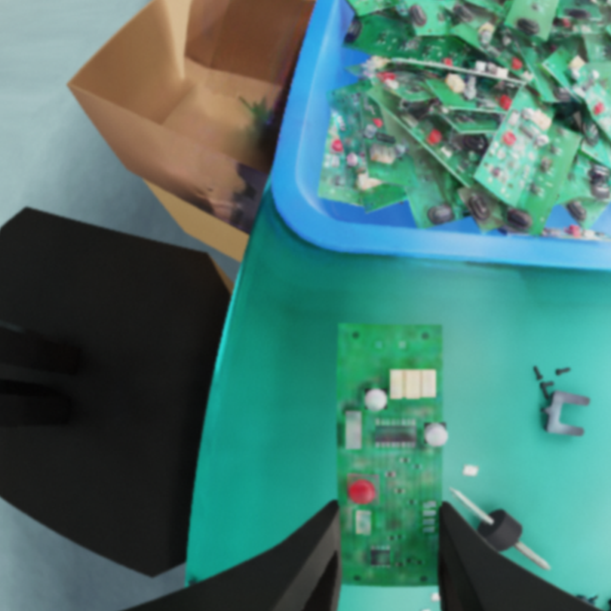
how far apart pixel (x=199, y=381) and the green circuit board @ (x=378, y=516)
about 60.1 cm
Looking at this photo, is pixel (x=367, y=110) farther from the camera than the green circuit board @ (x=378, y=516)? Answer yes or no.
yes
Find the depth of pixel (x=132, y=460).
about 63.8 cm
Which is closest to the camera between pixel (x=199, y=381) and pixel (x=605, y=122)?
pixel (x=605, y=122)
